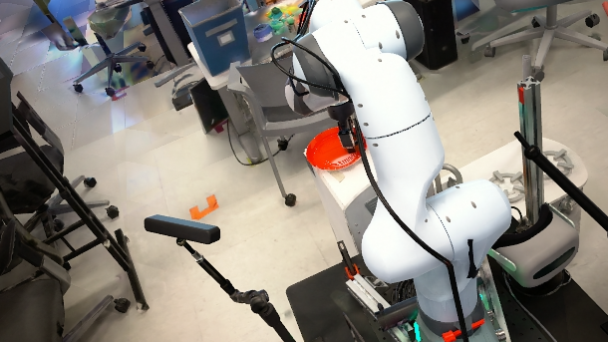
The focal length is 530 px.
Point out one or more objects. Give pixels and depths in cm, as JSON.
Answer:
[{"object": "red plate", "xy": [322, 155], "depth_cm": 152.5}]

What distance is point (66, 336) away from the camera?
2239 mm

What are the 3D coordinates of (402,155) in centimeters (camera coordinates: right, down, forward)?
(14.5, -2.4, 77.7)

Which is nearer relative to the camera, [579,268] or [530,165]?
[530,165]

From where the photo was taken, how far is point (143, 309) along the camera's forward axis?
2.355 metres

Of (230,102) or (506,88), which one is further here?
(230,102)

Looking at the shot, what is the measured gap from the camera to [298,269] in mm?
2309

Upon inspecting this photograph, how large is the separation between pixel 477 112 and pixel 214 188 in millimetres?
1458

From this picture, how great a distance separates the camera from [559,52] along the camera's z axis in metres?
2.886

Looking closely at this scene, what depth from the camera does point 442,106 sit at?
2841mm

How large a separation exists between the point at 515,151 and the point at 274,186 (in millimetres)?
1292

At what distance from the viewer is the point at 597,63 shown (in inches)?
107.51

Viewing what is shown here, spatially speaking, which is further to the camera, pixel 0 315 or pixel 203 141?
pixel 203 141

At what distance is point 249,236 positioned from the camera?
2.541 meters

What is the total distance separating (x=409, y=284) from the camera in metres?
1.210

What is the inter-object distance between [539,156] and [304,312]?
66.5cm

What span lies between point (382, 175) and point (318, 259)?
155.2 cm

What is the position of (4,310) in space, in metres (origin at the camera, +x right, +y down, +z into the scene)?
(-1.123, 0.523, 1.973)
